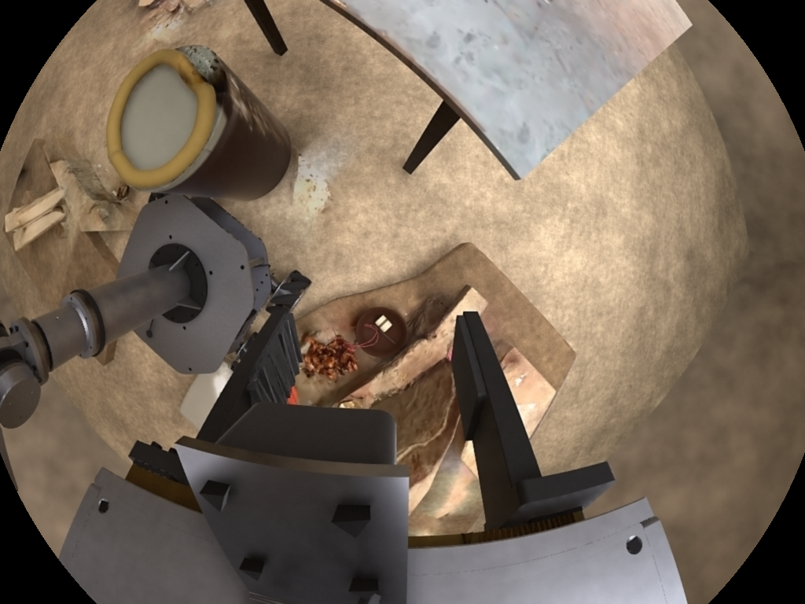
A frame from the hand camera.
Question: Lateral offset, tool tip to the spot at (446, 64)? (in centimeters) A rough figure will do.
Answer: Right: 5 cm

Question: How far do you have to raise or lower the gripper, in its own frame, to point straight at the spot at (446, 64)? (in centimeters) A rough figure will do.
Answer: Up: 15 cm

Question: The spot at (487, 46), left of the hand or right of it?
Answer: Right

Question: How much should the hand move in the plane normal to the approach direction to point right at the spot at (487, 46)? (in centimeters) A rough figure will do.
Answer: Right: 9 cm and up: 18 cm

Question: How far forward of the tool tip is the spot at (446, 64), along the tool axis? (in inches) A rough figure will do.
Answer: About 6 in

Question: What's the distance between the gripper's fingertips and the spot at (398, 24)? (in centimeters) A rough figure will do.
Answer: About 25 cm

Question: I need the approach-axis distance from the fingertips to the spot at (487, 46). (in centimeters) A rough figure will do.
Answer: About 16 cm

